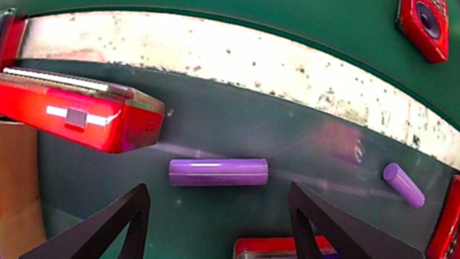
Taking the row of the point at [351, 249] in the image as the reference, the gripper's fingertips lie above it.
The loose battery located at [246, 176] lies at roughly 5.4 inches from the camera.
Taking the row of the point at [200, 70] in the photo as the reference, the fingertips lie below it.
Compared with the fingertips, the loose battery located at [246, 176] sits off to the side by 0.7 inches to the right.
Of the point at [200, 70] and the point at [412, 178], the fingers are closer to the point at [200, 70].
